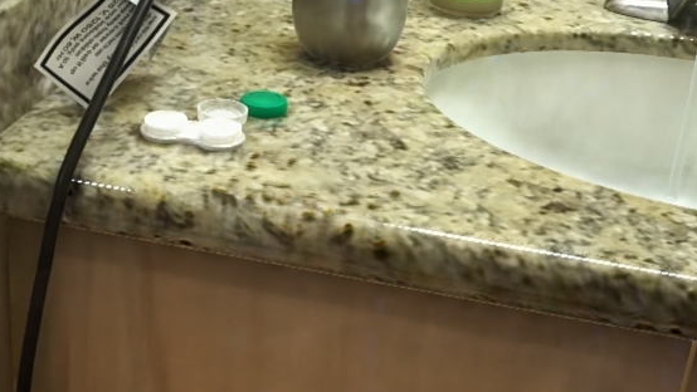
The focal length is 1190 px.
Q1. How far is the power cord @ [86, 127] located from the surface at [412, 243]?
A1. 0.197 metres

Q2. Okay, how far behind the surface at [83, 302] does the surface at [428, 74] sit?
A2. 0.161 metres

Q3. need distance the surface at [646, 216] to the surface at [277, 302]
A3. 0.222 metres

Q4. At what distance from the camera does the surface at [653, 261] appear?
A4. 0.638 metres

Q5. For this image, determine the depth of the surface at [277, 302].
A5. 0.712 metres

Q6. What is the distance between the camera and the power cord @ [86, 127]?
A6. 0.675 metres

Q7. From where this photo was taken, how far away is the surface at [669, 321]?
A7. 0.630 metres

